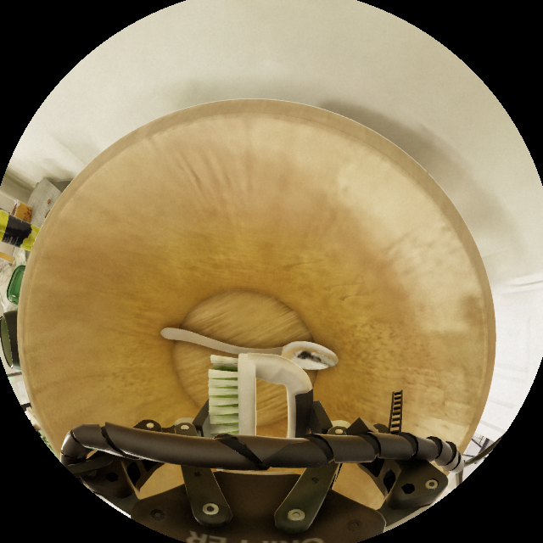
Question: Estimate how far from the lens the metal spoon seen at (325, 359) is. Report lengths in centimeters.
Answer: 16.8

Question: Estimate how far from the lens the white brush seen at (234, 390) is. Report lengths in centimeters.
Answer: 10.1

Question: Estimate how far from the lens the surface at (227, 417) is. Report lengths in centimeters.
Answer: 9.6

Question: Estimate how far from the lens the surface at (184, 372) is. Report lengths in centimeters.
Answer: 17.5

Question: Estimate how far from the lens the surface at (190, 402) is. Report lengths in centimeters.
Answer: 16.8

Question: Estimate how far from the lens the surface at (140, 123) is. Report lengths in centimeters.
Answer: 12.1

